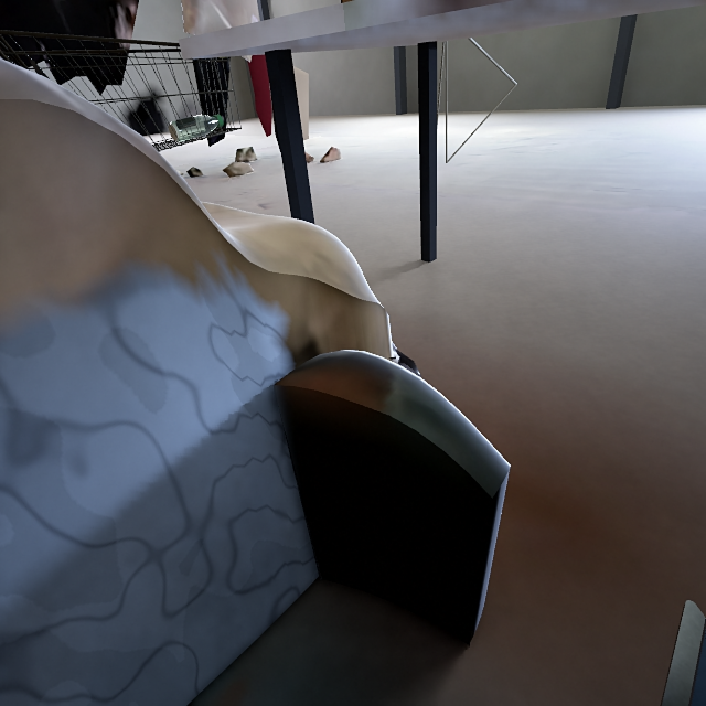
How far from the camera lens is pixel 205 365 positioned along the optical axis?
411 millimetres

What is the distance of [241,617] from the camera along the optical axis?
1.801 ft

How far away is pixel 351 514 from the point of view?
0.53 meters

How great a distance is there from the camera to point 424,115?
4.614ft

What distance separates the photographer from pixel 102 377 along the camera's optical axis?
34.7 centimetres

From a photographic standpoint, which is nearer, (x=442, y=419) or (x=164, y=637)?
(x=442, y=419)

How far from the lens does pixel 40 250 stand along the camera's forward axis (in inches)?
11.59

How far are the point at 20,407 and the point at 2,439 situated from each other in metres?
0.02

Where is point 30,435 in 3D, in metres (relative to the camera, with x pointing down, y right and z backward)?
(0.058, -0.228, -0.323)

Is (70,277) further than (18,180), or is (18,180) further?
(70,277)

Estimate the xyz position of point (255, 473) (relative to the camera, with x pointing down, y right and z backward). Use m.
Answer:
(0.131, -0.106, -0.496)

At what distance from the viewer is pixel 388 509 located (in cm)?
49.2

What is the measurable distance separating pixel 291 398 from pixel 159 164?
24.2cm

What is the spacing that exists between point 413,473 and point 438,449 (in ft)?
0.16

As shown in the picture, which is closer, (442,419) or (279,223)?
(442,419)

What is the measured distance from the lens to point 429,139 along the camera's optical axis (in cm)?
143.1

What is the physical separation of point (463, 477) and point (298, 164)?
88.2 cm
